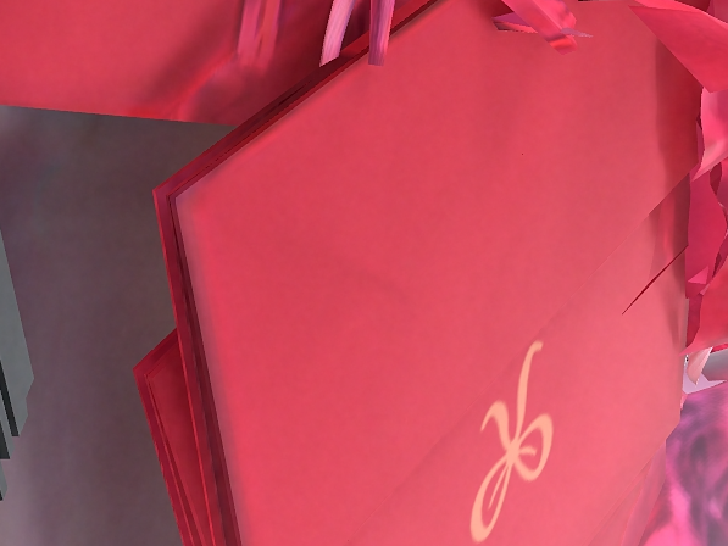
Say the depth of the spot at pixel (209, 23). Measure in m. Number only.
=> 0.166
I want to know how far the spot at pixel (233, 159) is from the spot at pixel (364, 143). Measure in m. Number only.
=> 0.025
Can you estimate how far the spot at pixel (584, 137) is from the spot at pixel (489, 95), in m? Number only.
=> 0.034
